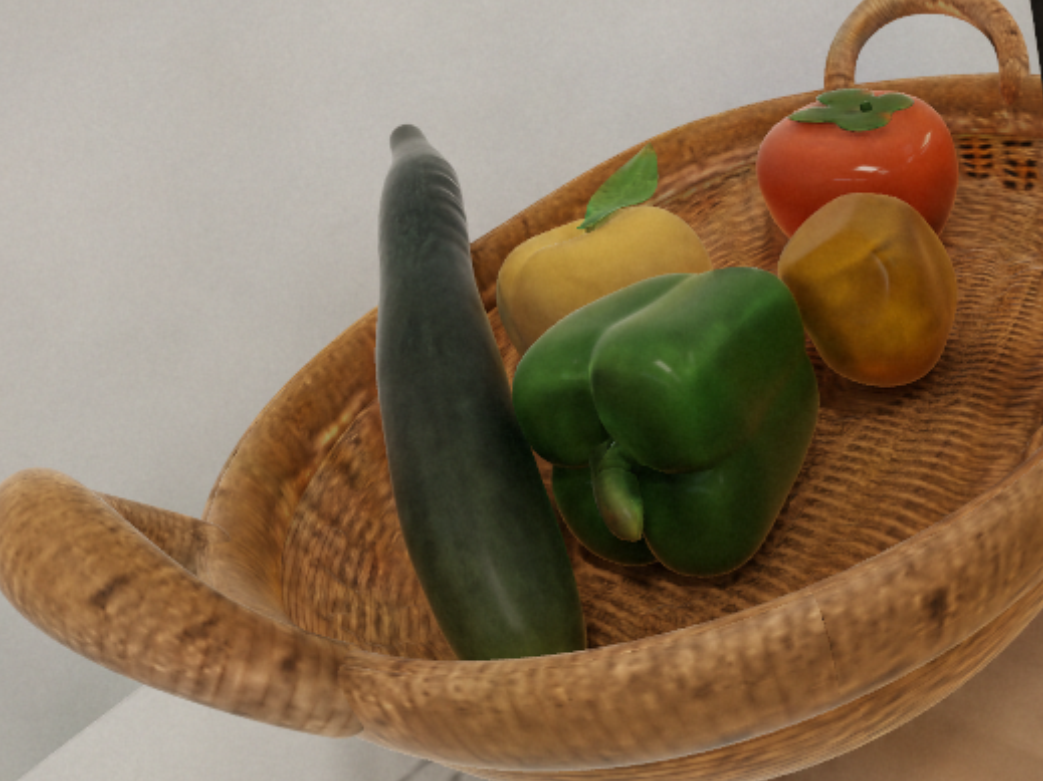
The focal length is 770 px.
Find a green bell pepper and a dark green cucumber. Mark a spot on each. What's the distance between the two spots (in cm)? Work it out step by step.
Green bell pepper: pixel (634, 450), depth ≈ 17.8 cm
Dark green cucumber: pixel (439, 430), depth ≈ 18.6 cm
Difference across the image ≈ 4.8 cm
Depth difference = 18.6 - 17.8 = 0.8 cm
Total distance = √(difference across the image² + depth difference²) = √(4.8² + 0.8²) = 4.9 cm
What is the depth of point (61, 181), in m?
0.355
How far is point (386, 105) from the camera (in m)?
0.455
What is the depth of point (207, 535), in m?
0.165
